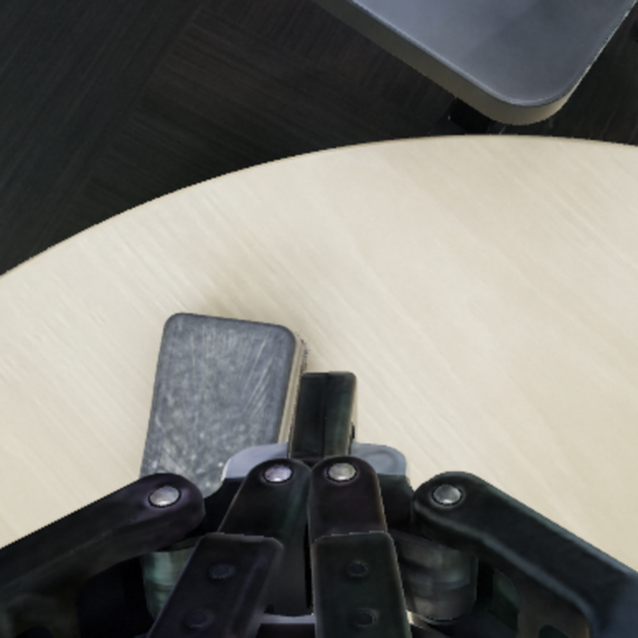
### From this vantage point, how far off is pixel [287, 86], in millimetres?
1072

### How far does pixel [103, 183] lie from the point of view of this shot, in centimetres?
105.5

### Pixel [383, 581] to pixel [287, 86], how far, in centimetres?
102.5

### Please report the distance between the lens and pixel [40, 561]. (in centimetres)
12.4

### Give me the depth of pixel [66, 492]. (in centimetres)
32.2

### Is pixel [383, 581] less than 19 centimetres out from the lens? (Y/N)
Y.

